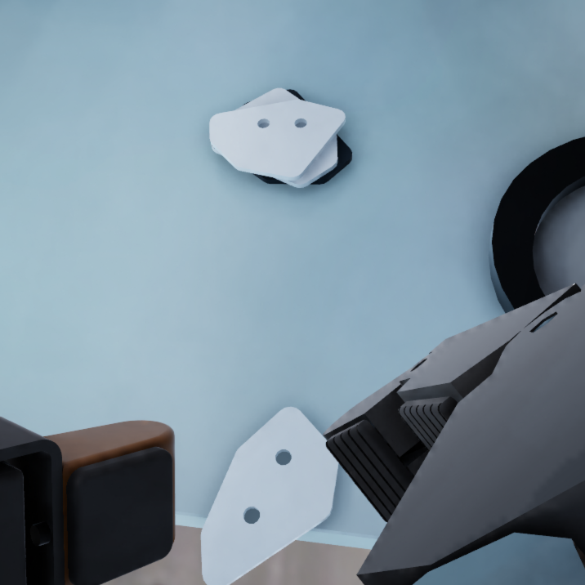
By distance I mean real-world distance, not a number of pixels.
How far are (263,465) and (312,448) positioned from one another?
22 millimetres

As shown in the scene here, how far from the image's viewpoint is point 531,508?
0.038 meters

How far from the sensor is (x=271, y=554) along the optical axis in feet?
0.933

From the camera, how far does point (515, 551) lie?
3.5 centimetres

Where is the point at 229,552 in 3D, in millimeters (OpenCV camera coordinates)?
(-25, 103, 286)

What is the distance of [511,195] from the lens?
0.349 meters

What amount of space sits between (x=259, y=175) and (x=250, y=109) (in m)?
0.042

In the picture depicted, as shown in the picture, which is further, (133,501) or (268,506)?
(268,506)

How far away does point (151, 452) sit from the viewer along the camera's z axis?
0.137 metres

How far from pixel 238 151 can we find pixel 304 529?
0.648ft

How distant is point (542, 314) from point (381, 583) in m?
0.049

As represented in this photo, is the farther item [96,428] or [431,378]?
[96,428]

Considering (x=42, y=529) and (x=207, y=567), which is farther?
(x=207, y=567)

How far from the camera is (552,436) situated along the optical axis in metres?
0.046

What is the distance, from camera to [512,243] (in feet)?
1.100

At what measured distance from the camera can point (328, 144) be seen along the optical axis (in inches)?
15.12

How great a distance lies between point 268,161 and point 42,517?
0.899 feet

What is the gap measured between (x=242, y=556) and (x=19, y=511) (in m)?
0.180

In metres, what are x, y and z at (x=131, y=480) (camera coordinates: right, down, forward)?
(-0.030, 0.035, 0.133)

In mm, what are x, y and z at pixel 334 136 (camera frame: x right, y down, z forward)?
(23, -84, 386)

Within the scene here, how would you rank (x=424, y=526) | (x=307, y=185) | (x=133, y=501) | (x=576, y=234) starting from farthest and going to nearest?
(x=307, y=185) → (x=576, y=234) → (x=133, y=501) → (x=424, y=526)

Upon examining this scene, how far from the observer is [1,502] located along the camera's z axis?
118 mm

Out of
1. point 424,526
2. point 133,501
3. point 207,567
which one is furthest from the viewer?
point 207,567
